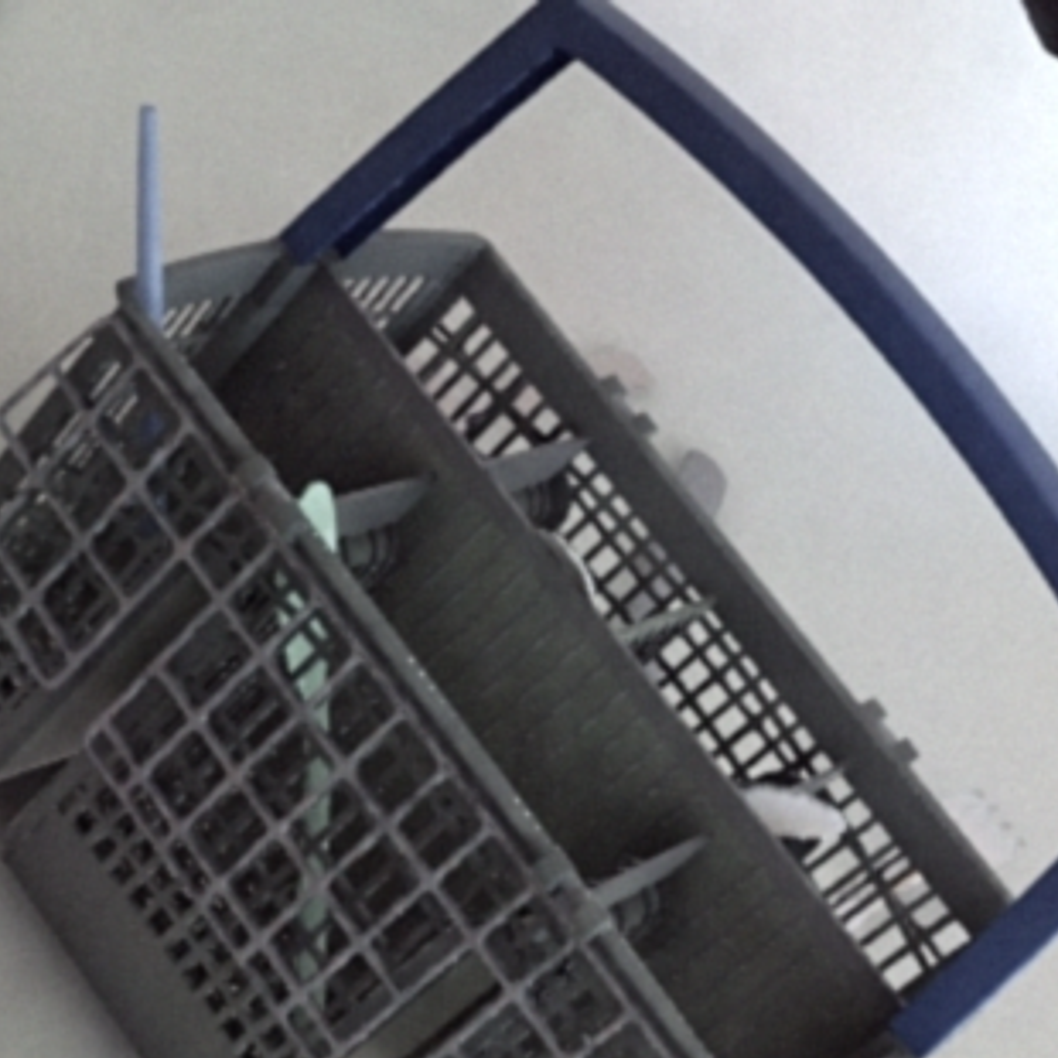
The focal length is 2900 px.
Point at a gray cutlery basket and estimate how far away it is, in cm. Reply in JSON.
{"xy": [503, 936], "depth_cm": 57.5}
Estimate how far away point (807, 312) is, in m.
1.120
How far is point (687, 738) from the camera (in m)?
0.621
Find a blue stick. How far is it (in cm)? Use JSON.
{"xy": [145, 291], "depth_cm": 59.7}
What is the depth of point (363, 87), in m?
1.015
